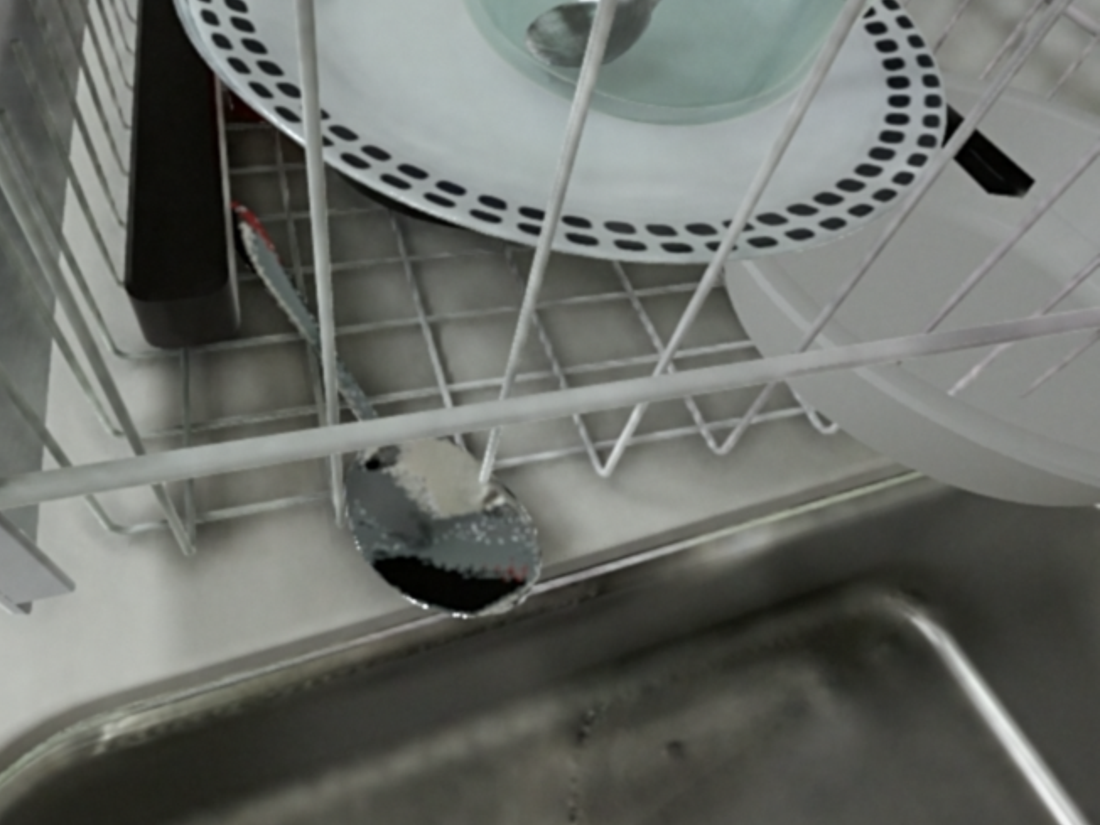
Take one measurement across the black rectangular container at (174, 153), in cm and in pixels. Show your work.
Physical span: about 3.8 cm
Edge pixels: (130, 157), (225, 149)
Apparent span = sqrt((225 - 130)^2 + (157 - 149)^2) = 95 px
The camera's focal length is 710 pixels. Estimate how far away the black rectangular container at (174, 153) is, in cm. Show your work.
Depth = focal length * physical span / apparent span = 710 * 3.8 / 95 = 28.4 cm
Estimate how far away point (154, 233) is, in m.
0.247
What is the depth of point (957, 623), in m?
0.350
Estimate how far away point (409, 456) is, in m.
0.224
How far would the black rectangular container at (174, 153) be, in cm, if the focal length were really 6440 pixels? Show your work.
Depth = focal length * physical span / apparent span = 6440 * 3.8 / 95 = 257.6 cm
